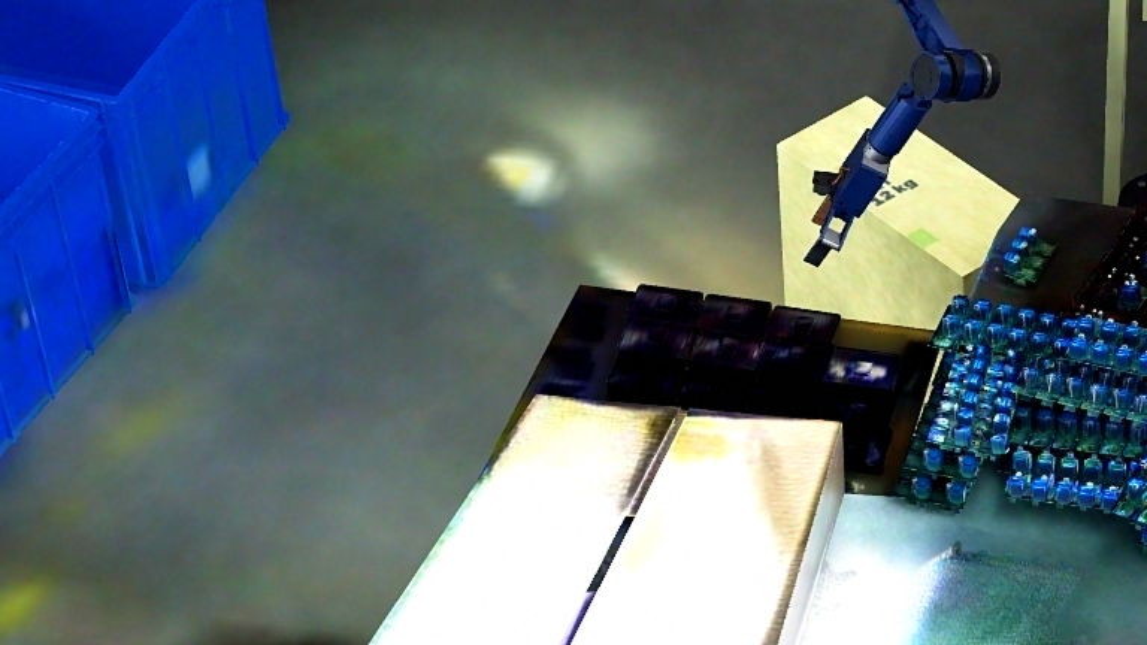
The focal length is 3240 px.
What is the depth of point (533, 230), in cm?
580.3
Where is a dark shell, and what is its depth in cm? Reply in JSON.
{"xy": [798, 320], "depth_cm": 440.7}
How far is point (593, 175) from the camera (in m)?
5.910
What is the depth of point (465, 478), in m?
5.331
